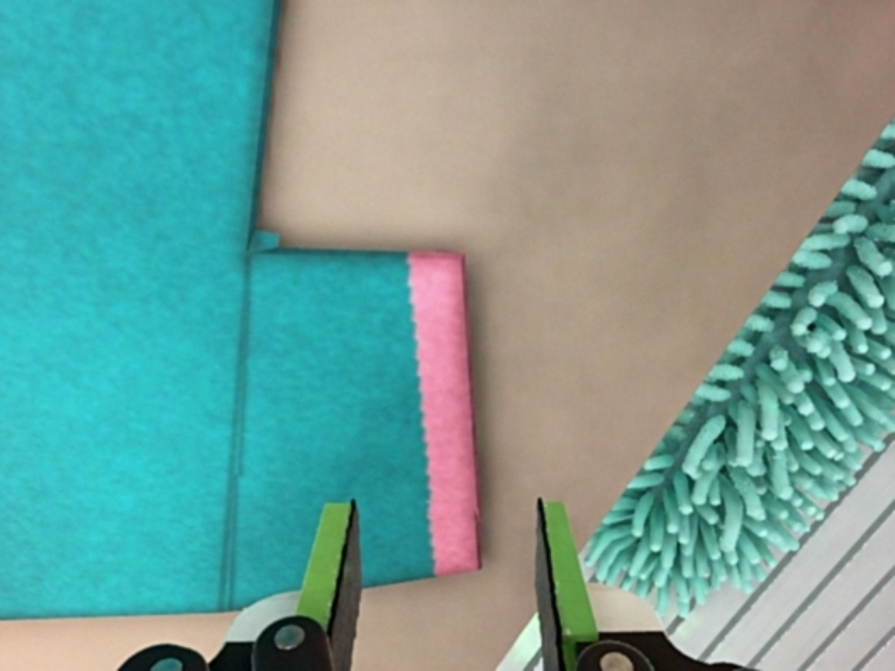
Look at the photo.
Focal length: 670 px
Point column 278, row 277 is to the right of the end effector, true? nope
Point column 369, row 10 is to the right of the end effector, true? nope
Point column 183, row 130 is to the right of the end effector, true? nope
How much does the wrist need to advance for the fingertips to be even with point column 183, row 130? 3.7 cm
what's the forward distance to point column 369, row 10 from the fingertips along the gripper's pointing direction 4.2 cm
Say the depth of point column 278, row 277. 16.8 cm
